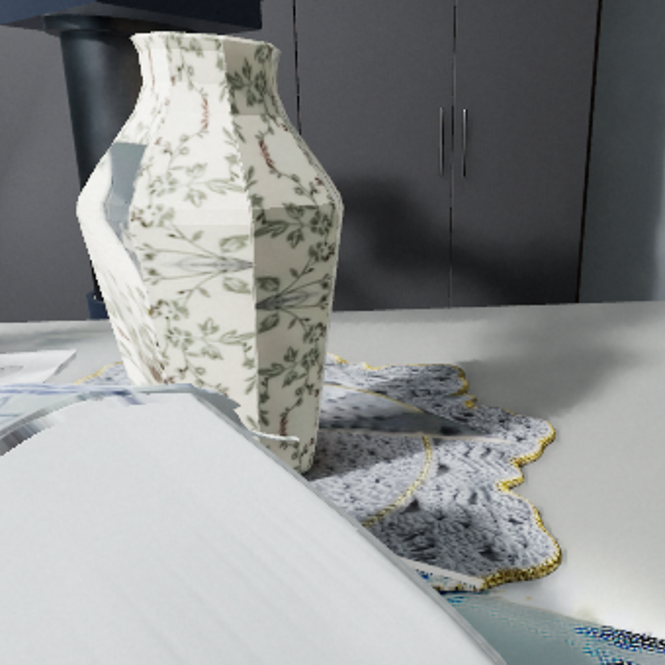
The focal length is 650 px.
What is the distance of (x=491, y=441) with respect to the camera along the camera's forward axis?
0.471 metres

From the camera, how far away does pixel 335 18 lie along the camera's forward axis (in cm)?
186.0

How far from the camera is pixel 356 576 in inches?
8.75

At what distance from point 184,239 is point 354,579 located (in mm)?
206

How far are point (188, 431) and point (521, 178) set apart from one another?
1926 millimetres

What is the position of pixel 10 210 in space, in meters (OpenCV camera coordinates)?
(-0.807, -0.329, 2.009)

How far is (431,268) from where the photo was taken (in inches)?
81.45

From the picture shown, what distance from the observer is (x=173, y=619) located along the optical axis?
0.195m

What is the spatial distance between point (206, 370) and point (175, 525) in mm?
175

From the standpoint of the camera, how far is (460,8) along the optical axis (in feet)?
6.059

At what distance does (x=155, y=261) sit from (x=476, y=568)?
0.756ft

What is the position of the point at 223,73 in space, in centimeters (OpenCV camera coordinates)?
(-5.1, -13.8, 36.9)

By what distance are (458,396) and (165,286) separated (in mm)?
281

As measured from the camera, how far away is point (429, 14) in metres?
1.853

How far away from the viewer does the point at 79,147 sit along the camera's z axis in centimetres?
86.8

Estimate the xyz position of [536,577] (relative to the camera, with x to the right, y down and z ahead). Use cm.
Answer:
(10.9, 12.9, 32.3)

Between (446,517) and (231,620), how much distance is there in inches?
8.20

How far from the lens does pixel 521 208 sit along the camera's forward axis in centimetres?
201.4
